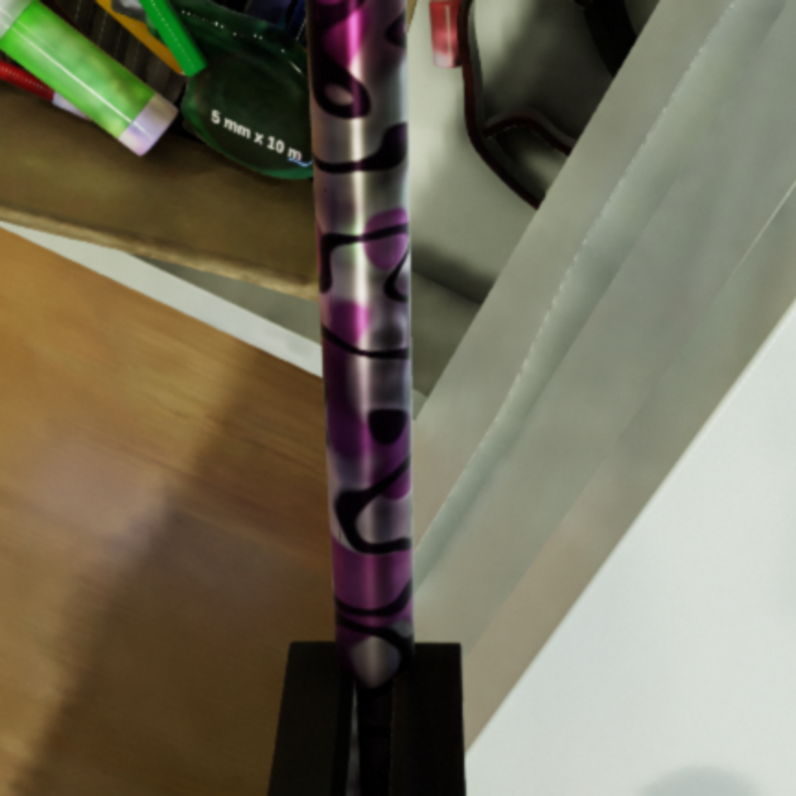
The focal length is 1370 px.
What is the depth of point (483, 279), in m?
0.645
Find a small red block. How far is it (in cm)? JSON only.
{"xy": [441, 43], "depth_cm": 58.0}
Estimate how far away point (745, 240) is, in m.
0.304
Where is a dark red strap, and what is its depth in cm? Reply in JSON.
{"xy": [474, 76], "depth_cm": 58.6}
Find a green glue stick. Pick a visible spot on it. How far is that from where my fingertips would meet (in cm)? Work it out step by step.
Where the fingertips would meet: at (379, 718), depth ≈ 14.4 cm
Green glue stick: at (0, 21), depth ≈ 42.8 cm
Ahead = object depth − fingertip depth = 42.8 − 14.4 = 28.4 cm
Right of the fingertips ≈ -13.1 cm
Down from the fingertips ≈ -15.1 cm
Total distance = √(ahead² + right² + down²) = √(28.4² + (-13.1)² + (-15.1)²) = 34.7 cm
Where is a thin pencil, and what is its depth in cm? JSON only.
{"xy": [374, 643], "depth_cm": 13.1}
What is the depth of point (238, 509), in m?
1.112
